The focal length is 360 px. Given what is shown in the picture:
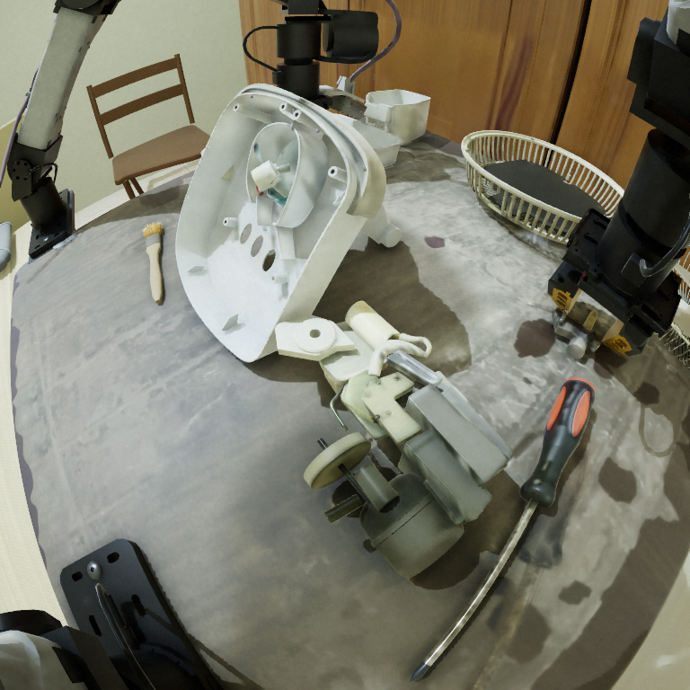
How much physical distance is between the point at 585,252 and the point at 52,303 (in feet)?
1.692

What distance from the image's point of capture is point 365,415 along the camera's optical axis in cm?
18.9

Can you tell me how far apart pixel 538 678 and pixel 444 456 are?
0.555ft

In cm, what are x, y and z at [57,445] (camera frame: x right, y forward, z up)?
(-23.0, 21.3, -8.0)

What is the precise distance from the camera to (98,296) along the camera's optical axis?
1.009 feet

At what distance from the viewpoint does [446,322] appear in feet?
0.944

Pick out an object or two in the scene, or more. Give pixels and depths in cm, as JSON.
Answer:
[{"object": "fan motor assembly", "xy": [455, 490], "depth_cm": 15.4}, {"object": "white plastic fan housing", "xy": [309, 172], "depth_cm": 21.1}, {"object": "cream fan guard", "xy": [472, 137], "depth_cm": 40.6}, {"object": "small bristle brush", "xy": [150, 238], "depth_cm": 34.8}]

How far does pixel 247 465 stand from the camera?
0.216m

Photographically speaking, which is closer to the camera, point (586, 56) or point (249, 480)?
point (249, 480)

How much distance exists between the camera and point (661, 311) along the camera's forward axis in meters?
0.185

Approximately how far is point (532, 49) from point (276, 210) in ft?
1.713

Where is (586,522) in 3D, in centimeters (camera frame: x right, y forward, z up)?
(16.7, 18.5, -12.3)

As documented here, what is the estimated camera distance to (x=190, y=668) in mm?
122

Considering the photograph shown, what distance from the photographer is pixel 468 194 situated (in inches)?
16.50

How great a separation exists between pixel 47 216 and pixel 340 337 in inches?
20.33

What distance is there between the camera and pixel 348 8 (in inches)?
22.77

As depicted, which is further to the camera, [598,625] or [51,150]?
[51,150]

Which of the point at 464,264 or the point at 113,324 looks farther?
the point at 464,264
